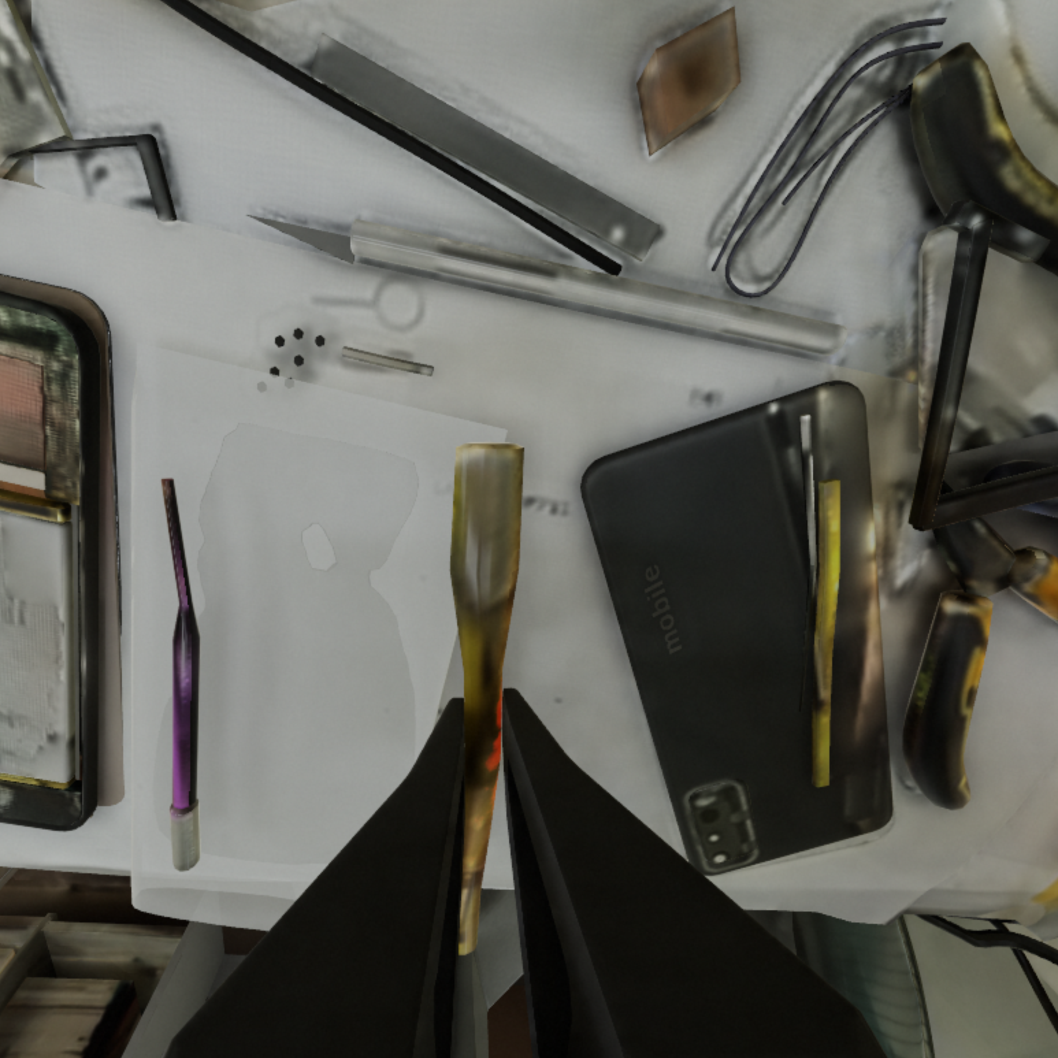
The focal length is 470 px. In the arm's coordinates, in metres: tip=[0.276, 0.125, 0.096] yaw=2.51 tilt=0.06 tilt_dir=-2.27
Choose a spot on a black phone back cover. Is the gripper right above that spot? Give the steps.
Black phone back cover: at (716, 574)
Going straight down, the gripper lands at: (478, 633)
Gap right in the picture ≈ 0.069 m
Gap up in the picture ≈ 0.021 m
Picture right, in the arm's axes = (cos(yaw), sin(yaw)) = (cos(2.51), sin(2.51)) = (-0.807, 0.590)
Picture up, in the arm's axes = (-sin(yaw), cos(yaw)) = (-0.590, -0.807)
Move = gap right * picture right + gap up * picture up = 0.069 * (-0.807, 0.590) + 0.021 * (-0.590, -0.807) = (-0.068, 0.024) m
New position = tip + move = (0.276, 0.125) + (-0.068, 0.024) = (0.208, 0.149) m
Length of the move = sqrt((-0.068)^2 + 0.024^2) = 0.072 m
Lined up (within 0.02 m)? 0.072 >= 0.02, so no
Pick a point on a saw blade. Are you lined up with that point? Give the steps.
Saw blade: at (511, 167)
Going straight down, the gripper lands at: (478, 633)
Gap right in the picture ≈ 0.008 m
Gap up in the picture ≈ 0.120 m
Picture right, in the arm's axes = (cos(yaw), sin(yaw)) = (cos(2.51), sin(2.51)) = (-0.807, 0.590)
Picture up, in the arm's axes = (-sin(yaw), cos(yaw)) = (-0.590, -0.807)
Move = gap right * picture right + gap up * picture up = 0.008 * (-0.807, 0.590) + 0.120 * (-0.590, -0.807) = (-0.077, -0.092) m
New position = tip + move = (0.276, 0.125) + (-0.077, -0.092) = (0.199, 0.033) m
Length of the move = sqrt((-0.077)^2 + (-0.092)^2) = 0.120 m
Lined up (within 0.02 m)? 0.120 >= 0.02, so no
